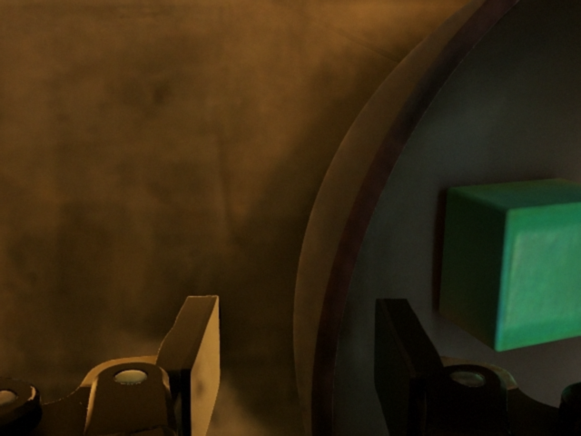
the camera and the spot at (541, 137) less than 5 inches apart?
No.

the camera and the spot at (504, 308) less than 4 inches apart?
No.

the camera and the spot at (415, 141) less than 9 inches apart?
Yes.

